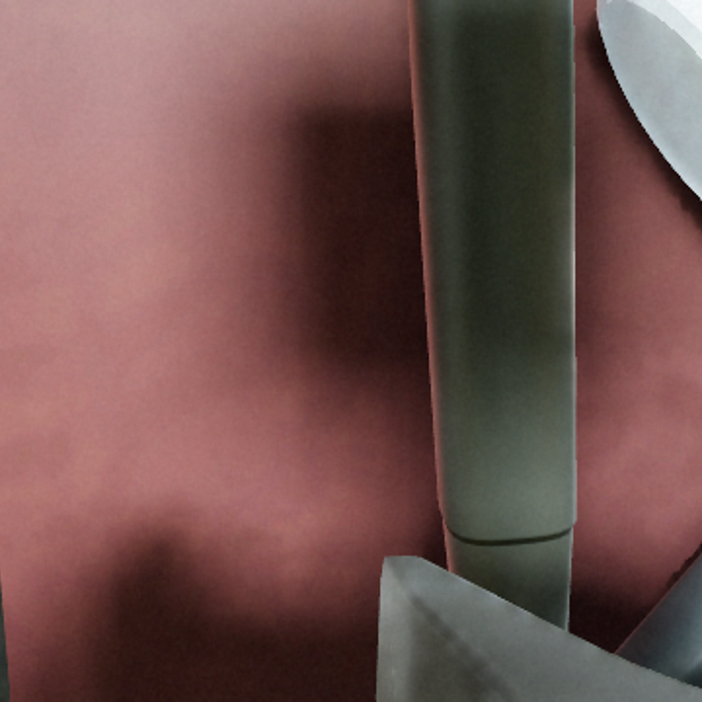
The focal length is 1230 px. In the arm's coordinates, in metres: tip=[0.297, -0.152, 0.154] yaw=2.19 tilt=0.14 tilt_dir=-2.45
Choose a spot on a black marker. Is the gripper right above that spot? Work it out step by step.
Black marker: at (470, 77)
Going straight down, the gripper lands at: (222, 421)
Offset right in the picture ≈ 0.025 m
Offset up in the picture ≈ 0.040 m
Picture right, in the arm's axes = (cos(yaw), sin(yaw)) = (cos(2.19), sin(2.19)) = (-0.580, 0.814)
Picture up, in the arm's axes = (-sin(yaw), cos(yaw)) = (-0.814, -0.580)
Move = offset right × picture right + offset up × picture up = 0.025 × (-0.580, 0.814) + 0.040 × (-0.814, -0.580) = (-0.047, -0.003) m
Target = tip + move = (0.297, -0.152) + (-0.047, -0.003) = (0.250, -0.155) m
Length of the move = √((-0.047)² + (-0.003)²) = 0.047 m
Lined up (within 0.02 m)? 0.047 ≥ 0.02, so no
